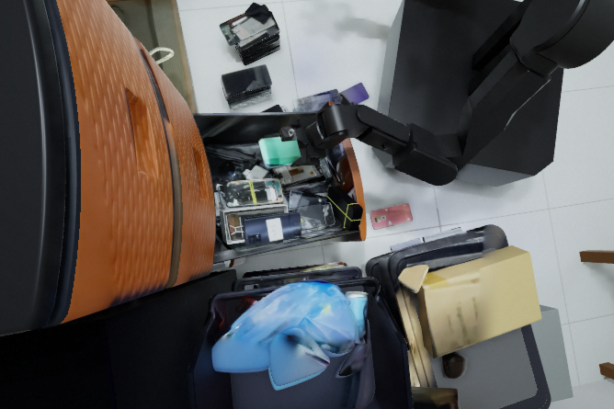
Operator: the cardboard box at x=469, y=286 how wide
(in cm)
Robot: 16.8
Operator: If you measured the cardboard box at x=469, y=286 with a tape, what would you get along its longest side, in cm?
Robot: 26.0
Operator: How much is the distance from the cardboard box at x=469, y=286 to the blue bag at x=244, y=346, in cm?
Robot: 47.9
